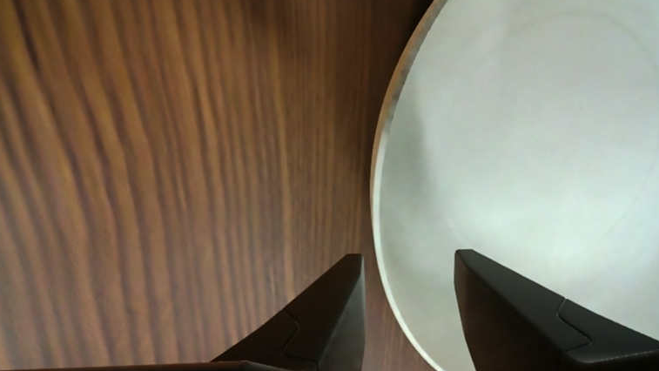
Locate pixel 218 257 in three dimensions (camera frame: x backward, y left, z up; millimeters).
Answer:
(-181, 44, -29)

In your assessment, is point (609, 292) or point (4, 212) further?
point (609, 292)

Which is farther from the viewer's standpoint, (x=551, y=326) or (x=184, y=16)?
(x=184, y=16)

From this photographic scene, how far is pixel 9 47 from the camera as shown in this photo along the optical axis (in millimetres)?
148

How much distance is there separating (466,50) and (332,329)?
0.14m

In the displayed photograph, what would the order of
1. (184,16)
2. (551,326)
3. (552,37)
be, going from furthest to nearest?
(552,37) → (184,16) → (551,326)

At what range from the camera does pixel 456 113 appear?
7.02 inches

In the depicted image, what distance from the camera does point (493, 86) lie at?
0.584ft

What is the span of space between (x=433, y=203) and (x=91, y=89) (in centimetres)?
13.2

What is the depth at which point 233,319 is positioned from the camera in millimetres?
191

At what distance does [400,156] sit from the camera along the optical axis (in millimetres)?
175

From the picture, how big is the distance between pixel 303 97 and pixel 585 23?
0.394 ft

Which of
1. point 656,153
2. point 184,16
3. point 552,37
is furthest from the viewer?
point 656,153

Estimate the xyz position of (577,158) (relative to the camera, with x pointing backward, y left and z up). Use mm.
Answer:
(-197, -114, 13)

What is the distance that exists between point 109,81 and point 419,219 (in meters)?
0.12

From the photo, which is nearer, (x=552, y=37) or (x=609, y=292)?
(x=552, y=37)

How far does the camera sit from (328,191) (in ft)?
0.60

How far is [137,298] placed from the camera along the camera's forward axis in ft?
0.59

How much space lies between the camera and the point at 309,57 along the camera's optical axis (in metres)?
0.17

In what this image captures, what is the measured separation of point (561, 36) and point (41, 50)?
18.6cm

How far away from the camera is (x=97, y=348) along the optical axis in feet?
0.60

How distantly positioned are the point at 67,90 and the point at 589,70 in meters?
0.20

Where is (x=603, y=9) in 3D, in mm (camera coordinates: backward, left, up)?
(-178, -114, 73)
